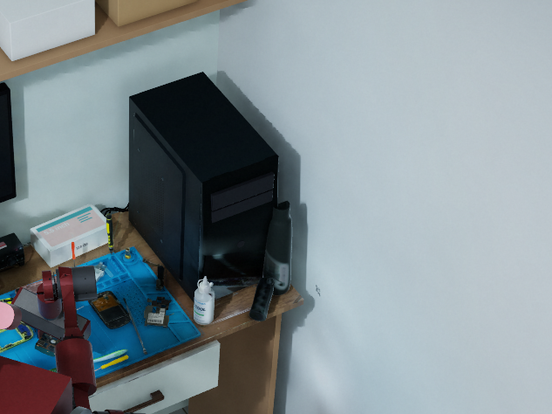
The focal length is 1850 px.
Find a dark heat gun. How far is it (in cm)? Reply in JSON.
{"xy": [279, 268], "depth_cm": 399.0}
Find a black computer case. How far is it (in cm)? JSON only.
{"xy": [182, 164], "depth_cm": 380.4}
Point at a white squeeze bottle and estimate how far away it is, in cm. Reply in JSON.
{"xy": [201, 309], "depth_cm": 394.9}
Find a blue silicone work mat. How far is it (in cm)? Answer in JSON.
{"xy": [129, 283], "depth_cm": 405.9}
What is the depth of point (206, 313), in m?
3.956
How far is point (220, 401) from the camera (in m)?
4.642
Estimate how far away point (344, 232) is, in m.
3.876
